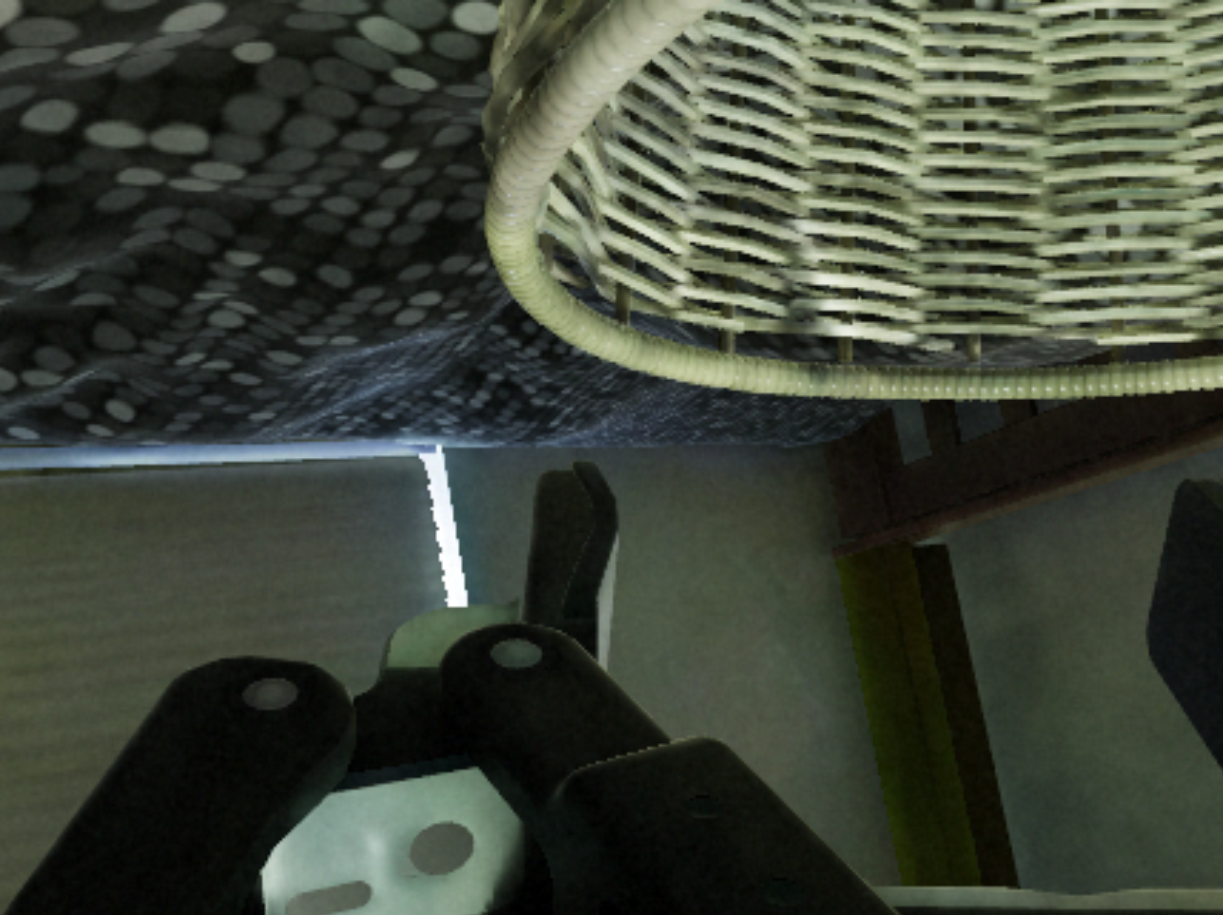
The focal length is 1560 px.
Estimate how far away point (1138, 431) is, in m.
1.355
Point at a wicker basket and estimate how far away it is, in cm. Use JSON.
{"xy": [523, 149], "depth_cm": 19.9}
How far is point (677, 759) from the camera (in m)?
0.100
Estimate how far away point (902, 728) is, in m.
1.613
